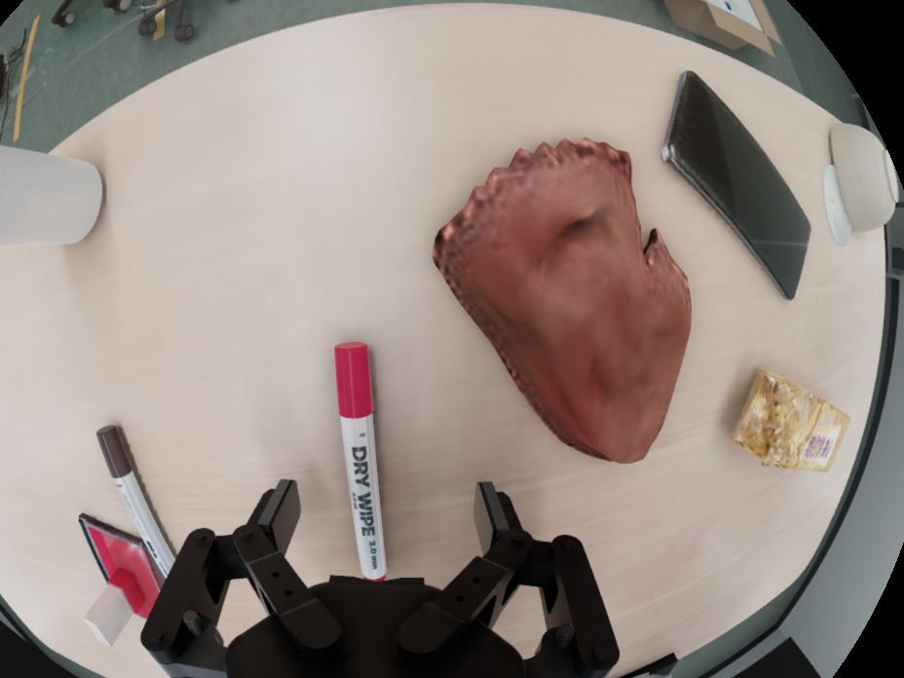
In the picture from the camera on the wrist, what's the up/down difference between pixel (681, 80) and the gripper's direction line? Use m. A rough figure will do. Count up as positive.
0.24
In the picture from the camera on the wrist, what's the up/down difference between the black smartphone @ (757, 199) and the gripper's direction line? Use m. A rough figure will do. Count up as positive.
0.17
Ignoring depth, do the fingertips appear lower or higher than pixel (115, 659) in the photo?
higher
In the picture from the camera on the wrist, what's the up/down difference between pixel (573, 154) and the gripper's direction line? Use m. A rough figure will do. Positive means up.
0.16
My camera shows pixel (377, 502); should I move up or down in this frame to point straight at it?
down
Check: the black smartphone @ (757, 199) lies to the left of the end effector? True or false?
false
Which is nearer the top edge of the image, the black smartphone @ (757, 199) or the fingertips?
the black smartphone @ (757, 199)
